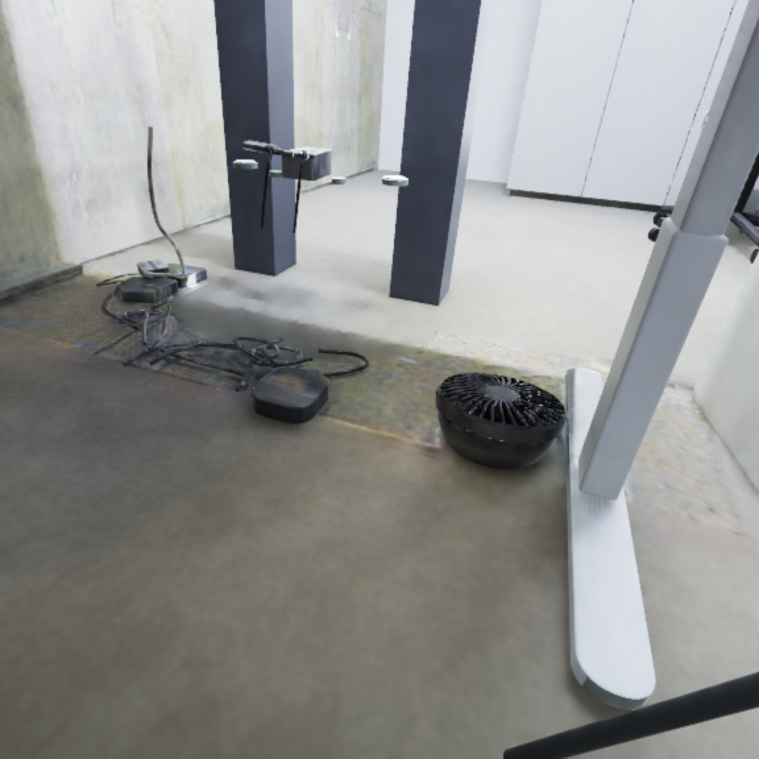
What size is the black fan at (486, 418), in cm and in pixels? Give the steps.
True size ≈ 18.4 cm
Edge pixels: (436, 406), (557, 436)
Apparent size = √((557 − 436)² + (436 − 406)²) = 125 px
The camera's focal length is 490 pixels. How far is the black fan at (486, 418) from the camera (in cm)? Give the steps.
Depth = focal length × true size / apparent size = 490 × 18.4 / 125 = 72.1 cm
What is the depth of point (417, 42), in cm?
107.6
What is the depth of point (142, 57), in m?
1.532
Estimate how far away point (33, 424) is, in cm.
81.5
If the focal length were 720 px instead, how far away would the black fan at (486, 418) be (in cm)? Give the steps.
Depth = focal length × true size / apparent size = 720 × 18.4 / 125 = 106.0 cm
